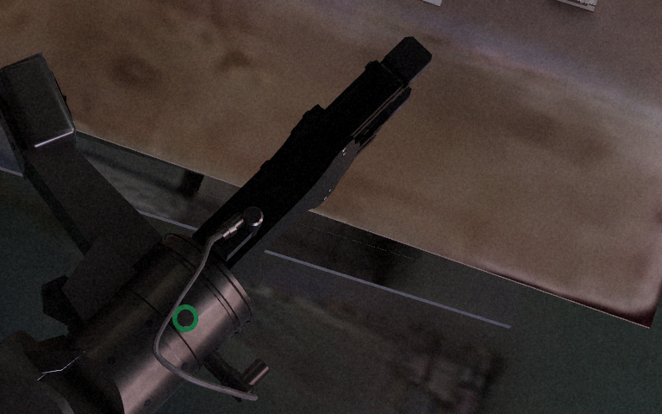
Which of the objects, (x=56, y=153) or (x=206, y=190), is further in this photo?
(x=206, y=190)

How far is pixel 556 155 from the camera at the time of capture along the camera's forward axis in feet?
4.648

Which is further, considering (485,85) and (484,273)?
(484,273)

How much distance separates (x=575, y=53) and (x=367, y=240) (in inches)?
24.54

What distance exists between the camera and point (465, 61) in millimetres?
1424

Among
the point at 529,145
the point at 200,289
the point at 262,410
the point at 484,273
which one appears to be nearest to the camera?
the point at 200,289

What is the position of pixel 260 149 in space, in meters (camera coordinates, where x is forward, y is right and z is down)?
(1.419, -0.042, -0.035)

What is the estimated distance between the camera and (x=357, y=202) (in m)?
1.415

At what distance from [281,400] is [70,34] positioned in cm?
79.7

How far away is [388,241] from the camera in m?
2.024

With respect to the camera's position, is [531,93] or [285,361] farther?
[285,361]

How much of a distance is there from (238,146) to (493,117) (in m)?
0.155

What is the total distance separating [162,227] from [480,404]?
13.24 inches

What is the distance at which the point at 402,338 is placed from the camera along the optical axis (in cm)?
217.1

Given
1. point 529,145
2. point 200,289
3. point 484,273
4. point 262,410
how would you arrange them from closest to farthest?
point 200,289 → point 529,145 → point 484,273 → point 262,410

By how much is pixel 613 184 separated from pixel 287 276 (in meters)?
0.797

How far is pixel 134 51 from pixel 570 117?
26.6 centimetres

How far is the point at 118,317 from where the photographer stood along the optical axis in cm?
113.1

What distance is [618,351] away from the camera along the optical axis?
7.110 feet

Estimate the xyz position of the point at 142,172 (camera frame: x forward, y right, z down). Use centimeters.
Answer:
(203.5, -16.3, -3.0)

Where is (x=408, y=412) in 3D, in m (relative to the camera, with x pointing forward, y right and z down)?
(2.163, 0.071, 0.189)

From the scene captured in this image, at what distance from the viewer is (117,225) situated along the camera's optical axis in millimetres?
1154

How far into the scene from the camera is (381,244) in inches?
79.67
